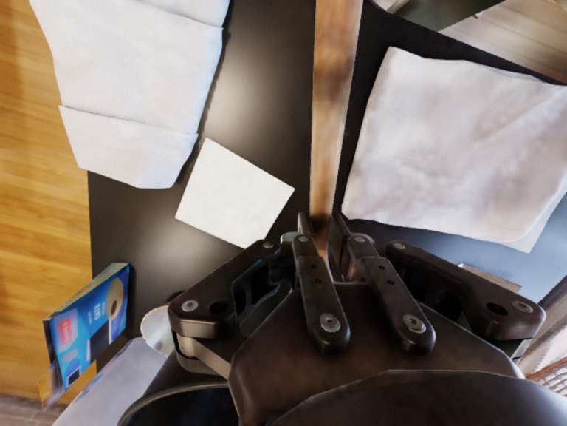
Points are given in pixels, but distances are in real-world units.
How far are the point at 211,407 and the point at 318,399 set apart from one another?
474 millimetres

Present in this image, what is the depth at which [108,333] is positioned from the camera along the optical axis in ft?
1.67

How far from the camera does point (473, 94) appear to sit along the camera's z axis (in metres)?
0.34

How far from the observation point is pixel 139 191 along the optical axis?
1.404ft

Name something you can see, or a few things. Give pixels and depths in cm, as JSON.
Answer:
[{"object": "white napkin", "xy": [244, 194], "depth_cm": 42.5}, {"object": "wooden spoon", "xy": [329, 92], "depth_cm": 13.2}, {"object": "large white cloth", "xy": [449, 123], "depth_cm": 35.8}, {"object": "blue snack box", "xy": [71, 357], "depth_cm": 42.0}]

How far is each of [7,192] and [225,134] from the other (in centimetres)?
158.5

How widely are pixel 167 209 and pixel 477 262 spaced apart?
2.032 ft

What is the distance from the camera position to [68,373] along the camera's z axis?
0.43m

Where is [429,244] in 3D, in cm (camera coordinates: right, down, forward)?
(28.6, 6.2, 46.9)

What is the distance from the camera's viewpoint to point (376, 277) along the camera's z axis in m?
0.09

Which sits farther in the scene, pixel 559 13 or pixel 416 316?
pixel 559 13

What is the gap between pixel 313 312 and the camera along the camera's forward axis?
0.07 m

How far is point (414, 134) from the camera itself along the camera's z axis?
36.8cm

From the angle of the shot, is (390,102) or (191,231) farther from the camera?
(191,231)

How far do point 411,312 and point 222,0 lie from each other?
38.7 cm

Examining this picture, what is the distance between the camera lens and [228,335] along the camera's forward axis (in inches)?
3.13

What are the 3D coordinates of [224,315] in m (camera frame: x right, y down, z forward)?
(-0.019, 0.033, 0.077)

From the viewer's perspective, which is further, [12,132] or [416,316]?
[12,132]
